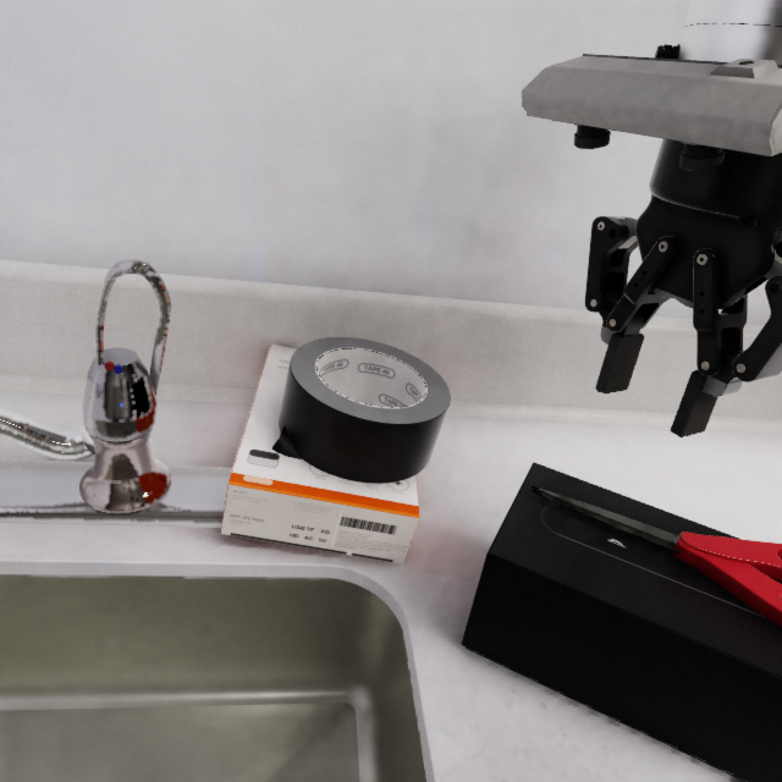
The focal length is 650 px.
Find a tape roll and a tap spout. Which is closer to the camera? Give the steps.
Tape roll: at (376, 387), depth ≈ 50.7 cm
Tap spout: at (67, 450), depth ≈ 41.3 cm
Compare the depths: 41.3 < 50.7
Closer: tap spout
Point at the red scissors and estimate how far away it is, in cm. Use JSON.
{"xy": [720, 562], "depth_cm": 35.3}
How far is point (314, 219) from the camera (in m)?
0.541
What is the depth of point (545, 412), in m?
0.639
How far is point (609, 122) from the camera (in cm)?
29.0
